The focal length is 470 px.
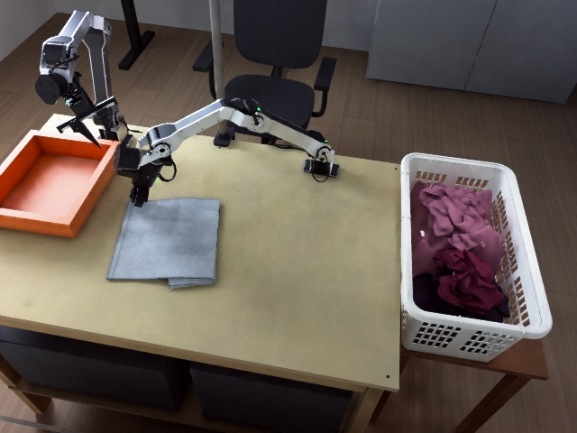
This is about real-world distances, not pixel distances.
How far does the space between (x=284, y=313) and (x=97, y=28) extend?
3.070ft

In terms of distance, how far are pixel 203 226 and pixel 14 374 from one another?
0.875 metres

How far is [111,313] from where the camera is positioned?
3.703 ft

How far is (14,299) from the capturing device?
1142 mm

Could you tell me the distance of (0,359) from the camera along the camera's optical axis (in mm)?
1469

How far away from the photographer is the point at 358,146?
2926mm

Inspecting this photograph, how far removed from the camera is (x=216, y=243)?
4.207 feet

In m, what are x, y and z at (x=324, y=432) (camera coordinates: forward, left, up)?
(1.443, -0.110, -0.669)

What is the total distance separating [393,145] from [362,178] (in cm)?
155.6

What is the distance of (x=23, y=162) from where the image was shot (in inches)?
55.66

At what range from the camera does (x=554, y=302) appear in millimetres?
2211

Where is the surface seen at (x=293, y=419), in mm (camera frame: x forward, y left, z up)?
(1407, -15, -615)

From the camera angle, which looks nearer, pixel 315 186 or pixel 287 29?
pixel 315 186

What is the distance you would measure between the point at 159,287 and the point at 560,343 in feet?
5.958

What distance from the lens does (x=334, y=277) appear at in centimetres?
122.7

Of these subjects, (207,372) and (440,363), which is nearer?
(207,372)

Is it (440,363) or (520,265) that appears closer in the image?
(520,265)
